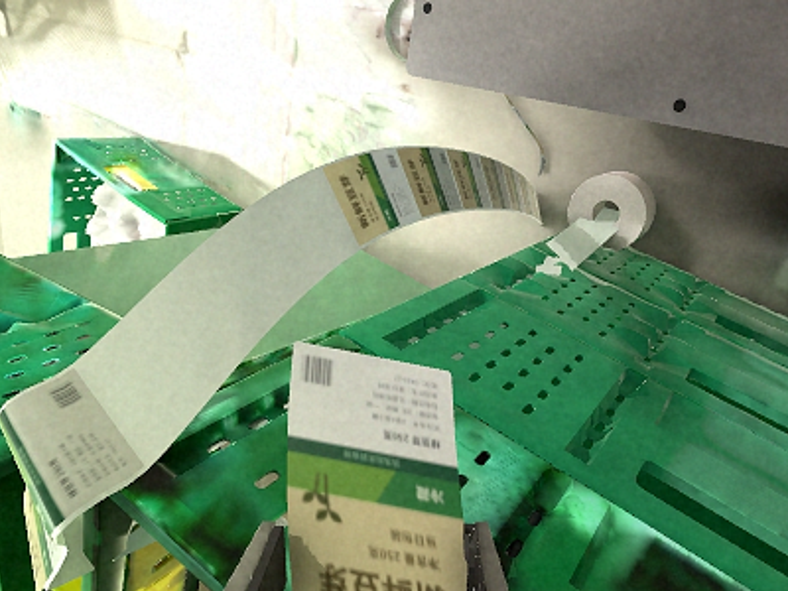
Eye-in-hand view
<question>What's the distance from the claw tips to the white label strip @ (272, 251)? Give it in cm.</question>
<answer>My estimate: 19.9 cm.</answer>
